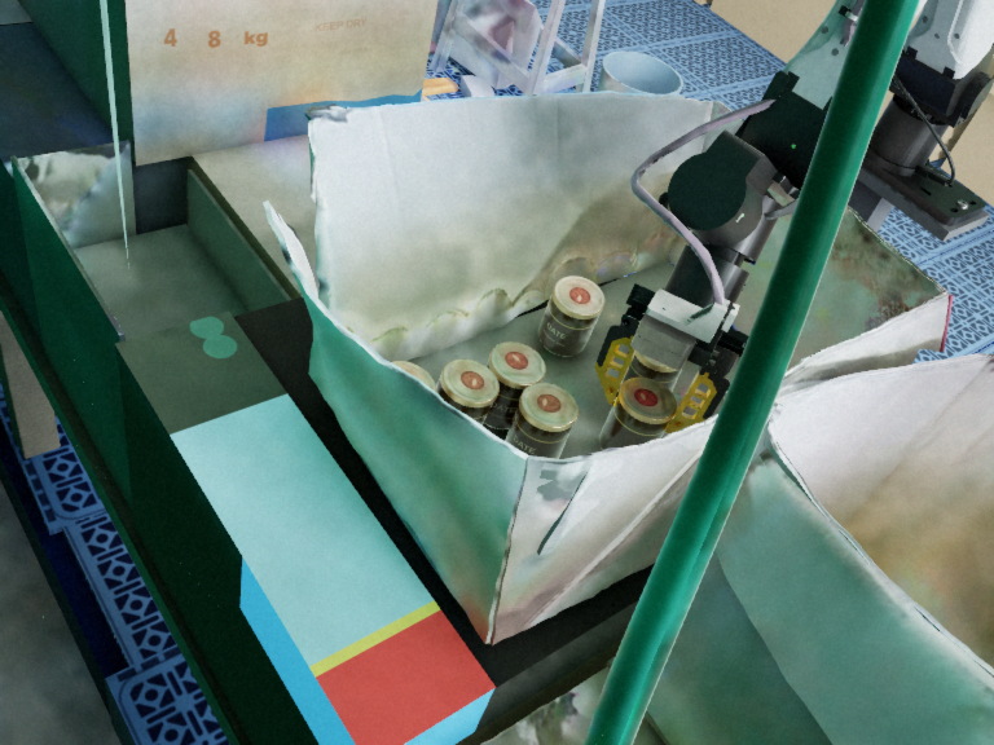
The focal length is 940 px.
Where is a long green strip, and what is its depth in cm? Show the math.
Position in the image: (809, 255)
Endpoints: (737, 367), (781, 383)
Size in the image = √((781 − 737)² + (383 − 367)²) = 47 px
Real size ≈ 1.0 cm
Depth = focal length × real size / size in the image = 940 × 1.0 / 47 = 20.0 cm
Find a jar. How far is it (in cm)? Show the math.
Position in the image: (567, 314)
Endpoints: (553, 352), (586, 279)
Size in the image = √((586 − 553)² + (352 − 279)²) = 80 px
Real size ≈ 7.5 cm
Depth = focal length × real size / size in the image = 940 × 7.5 / 80 = 88.1 cm
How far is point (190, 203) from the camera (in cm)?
106.0
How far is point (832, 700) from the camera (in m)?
0.516
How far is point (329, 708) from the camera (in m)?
0.616
